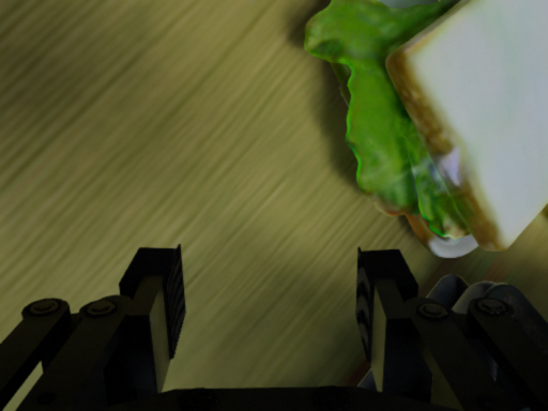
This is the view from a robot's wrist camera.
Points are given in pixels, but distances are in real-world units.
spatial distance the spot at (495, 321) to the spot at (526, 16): 23 cm.
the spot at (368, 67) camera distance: 26 cm.
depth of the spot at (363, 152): 26 cm.
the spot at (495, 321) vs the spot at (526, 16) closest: The spot at (495, 321).
